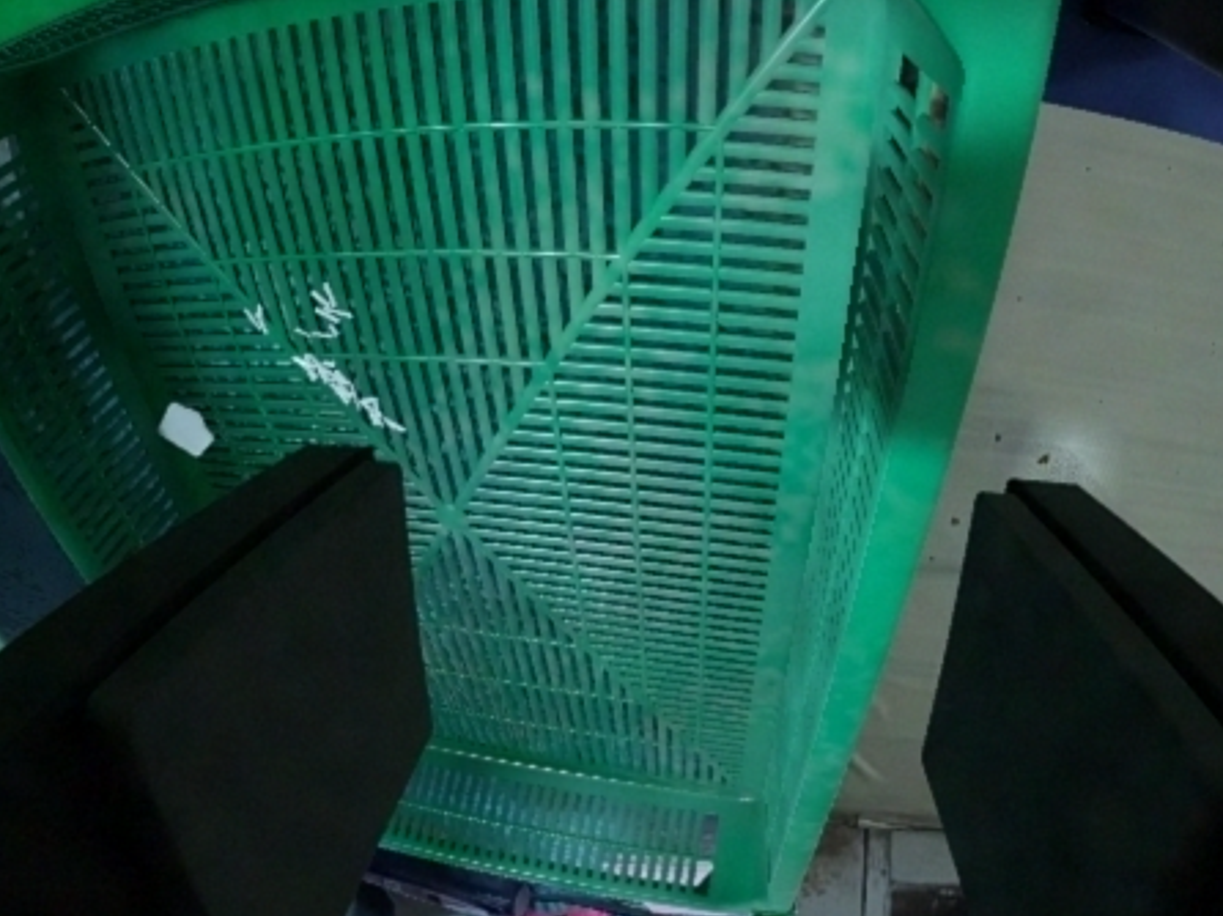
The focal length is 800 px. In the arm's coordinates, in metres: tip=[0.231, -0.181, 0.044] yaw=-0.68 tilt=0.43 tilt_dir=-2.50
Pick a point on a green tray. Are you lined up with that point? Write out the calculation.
Green tray: at (867, 442)
Going straight down, the gripper lands at: (786, 127)
Error right in the picture ~ 0.027 m
Error up in the picture ~ -0.057 m
Picture right, in the arm's axes = (cos(yaw), sin(yaw)) = (cos(-0.68), sin(-0.68)) = (0.778, -0.629)
Picture up, in the arm's axes = (-sin(yaw), cos(yaw)) = (0.629, 0.778)
Move = error right * picture right + error up * picture up = 0.027 * (0.778, -0.629) + (-0.057) * (0.629, 0.778) = (-0.015, -0.061) m
New position = tip + move = (0.231, -0.181) + (-0.015, -0.061) = (0.216, -0.242) m
Length of the move = sqrt((-0.015)**2 + (-0.061)**2) = 0.063 m
Lined up (within 0.02 m)? 0.063 >= 0.02, so no
